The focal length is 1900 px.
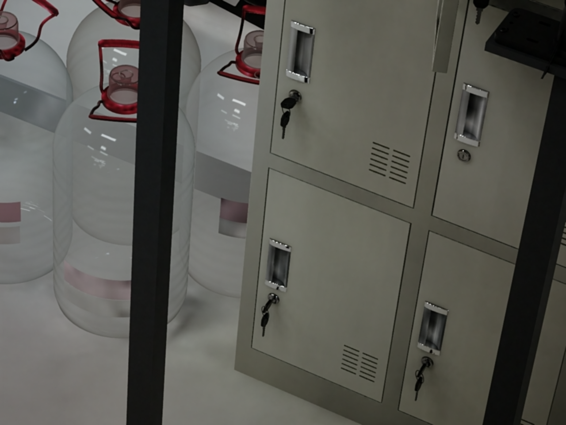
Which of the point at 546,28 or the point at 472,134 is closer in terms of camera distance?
the point at 546,28

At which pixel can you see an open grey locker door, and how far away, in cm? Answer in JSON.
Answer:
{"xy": [442, 21], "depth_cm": 250.8}

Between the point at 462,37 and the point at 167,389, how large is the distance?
964 millimetres

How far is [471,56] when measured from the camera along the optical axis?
2818 millimetres

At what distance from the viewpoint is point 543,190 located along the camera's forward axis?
2335 mm

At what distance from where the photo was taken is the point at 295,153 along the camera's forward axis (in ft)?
10.154

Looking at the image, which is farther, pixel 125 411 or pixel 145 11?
pixel 125 411

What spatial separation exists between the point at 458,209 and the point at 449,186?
0.145 ft

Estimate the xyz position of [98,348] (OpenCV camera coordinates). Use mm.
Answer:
(-339, 249, 3487)

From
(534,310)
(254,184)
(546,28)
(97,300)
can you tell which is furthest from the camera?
(97,300)

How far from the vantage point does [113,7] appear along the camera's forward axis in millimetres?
3473

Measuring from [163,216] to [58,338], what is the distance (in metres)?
0.861

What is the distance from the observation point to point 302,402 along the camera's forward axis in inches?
134.69

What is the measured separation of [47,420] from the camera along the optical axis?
3342 mm

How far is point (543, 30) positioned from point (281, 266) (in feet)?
3.694

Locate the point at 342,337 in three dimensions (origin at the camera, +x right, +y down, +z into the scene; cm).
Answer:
(10.3, 21.7, 328.7)

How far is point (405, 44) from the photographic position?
2.863m

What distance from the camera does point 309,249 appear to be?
3.203m
